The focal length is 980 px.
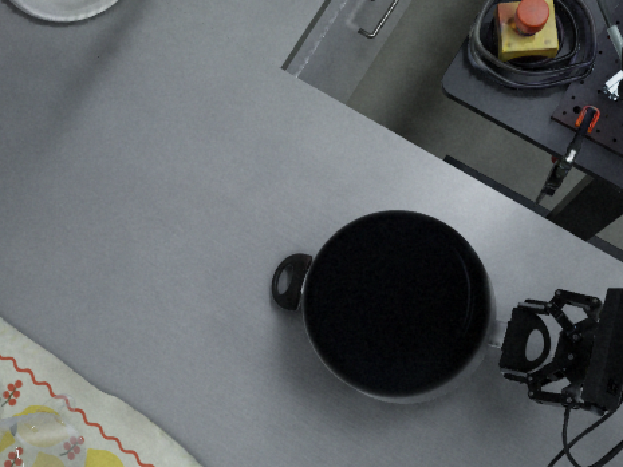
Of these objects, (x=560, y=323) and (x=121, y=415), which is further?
(x=121, y=415)

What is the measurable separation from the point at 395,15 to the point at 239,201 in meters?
0.972

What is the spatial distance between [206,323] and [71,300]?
19.9cm

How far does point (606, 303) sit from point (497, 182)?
112.6 centimetres

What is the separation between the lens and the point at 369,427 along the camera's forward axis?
1343 mm

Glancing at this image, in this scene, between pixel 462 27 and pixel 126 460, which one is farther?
pixel 462 27

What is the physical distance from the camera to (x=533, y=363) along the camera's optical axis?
125.0 cm

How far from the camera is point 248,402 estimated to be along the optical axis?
135.6 centimetres

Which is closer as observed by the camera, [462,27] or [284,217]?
[284,217]

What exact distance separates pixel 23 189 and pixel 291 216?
398 millimetres

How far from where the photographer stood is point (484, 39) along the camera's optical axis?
1391 millimetres

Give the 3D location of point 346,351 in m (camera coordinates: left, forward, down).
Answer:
(-0.043, 1.215, 0.145)

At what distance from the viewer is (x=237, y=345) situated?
1369mm

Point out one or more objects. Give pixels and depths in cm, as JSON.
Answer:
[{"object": "black cooking pot", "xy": [432, 300], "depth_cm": 120.3}]

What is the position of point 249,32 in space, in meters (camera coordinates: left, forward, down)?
(0.092, 1.447, -0.300)

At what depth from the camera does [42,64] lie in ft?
4.767

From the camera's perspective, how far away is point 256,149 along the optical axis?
141.6cm

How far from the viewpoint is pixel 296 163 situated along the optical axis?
141.0 cm
